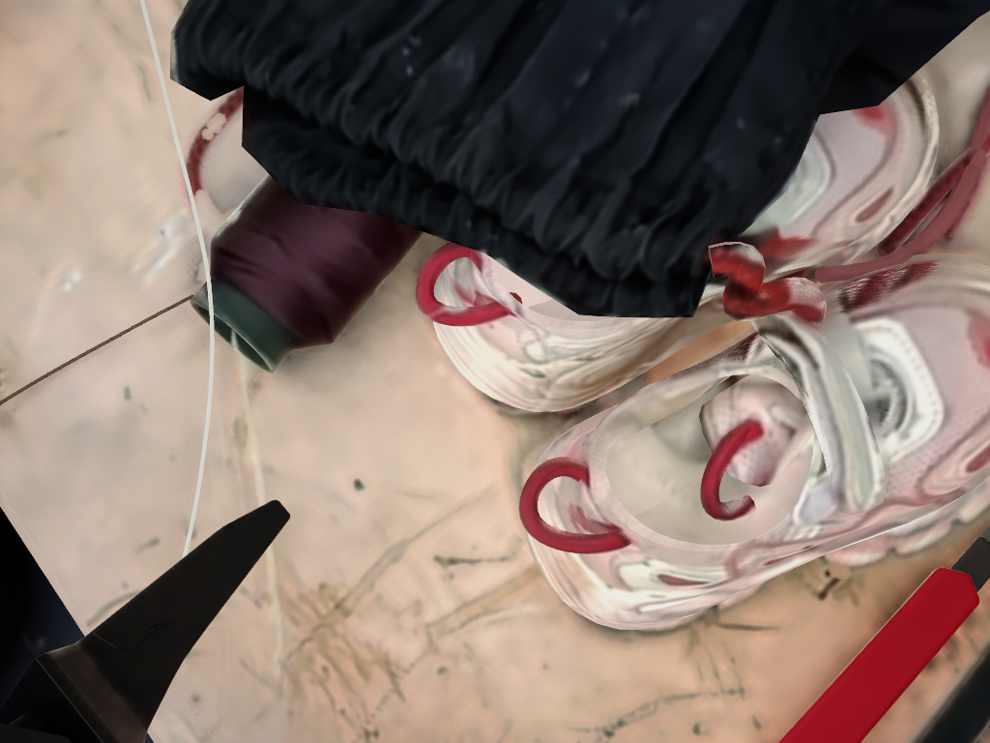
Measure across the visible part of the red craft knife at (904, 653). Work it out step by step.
True size ≈ 1.6 cm
Opposite edges: (878, 630), (922, 670)
Size in the image = sqrt((922 - 878)^2 + (670 - 630)^2) = 59 px
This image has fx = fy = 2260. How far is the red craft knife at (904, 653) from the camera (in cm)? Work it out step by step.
Depth = focal length * true size / size in the image = 2260 * 1.6 / 59 = 61.3 cm
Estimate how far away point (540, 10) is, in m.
0.600
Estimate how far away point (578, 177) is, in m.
0.590
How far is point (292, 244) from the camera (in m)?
0.636
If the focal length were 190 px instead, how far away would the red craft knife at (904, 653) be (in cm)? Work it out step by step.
Depth = focal length * true size / size in the image = 190 * 1.6 / 59 = 5.2 cm
